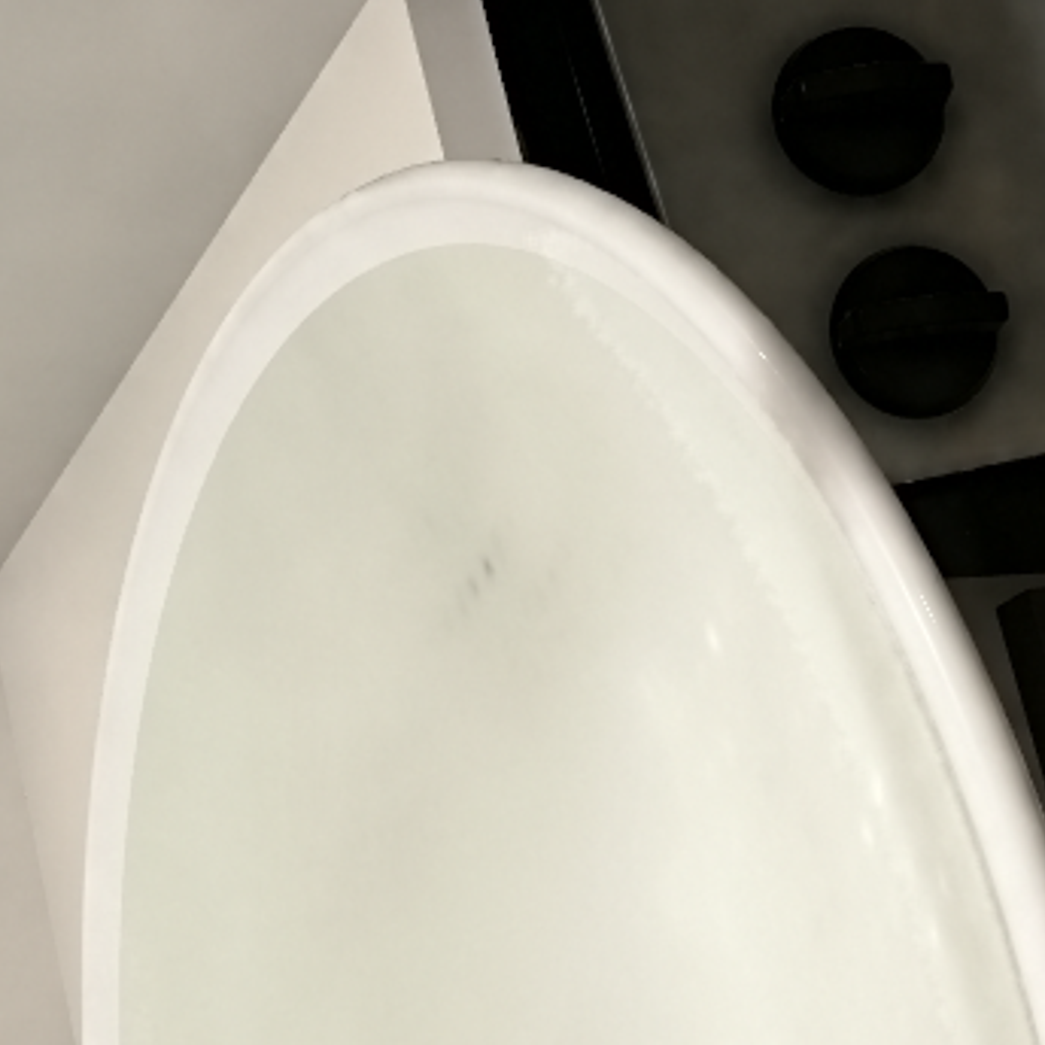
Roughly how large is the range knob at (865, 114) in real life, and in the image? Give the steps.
True size ≈ 5.3 cm
Endpoints: (781, 72), (935, 149)
Size in pixels = √((935 − 781)² + (149 − 72)²) = 172 px
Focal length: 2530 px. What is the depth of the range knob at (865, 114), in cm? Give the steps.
Depth = focal length × true size / size in pixels = 2530 × 5.3 / 172 = 78.0 cm
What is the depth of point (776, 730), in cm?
20.4
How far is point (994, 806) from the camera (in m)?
0.15
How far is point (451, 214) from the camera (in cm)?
21.2
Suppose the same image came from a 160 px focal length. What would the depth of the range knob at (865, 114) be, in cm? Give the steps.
Depth = focal length × true size / size in pixels = 160 × 5.3 / 172 = 4.9 cm
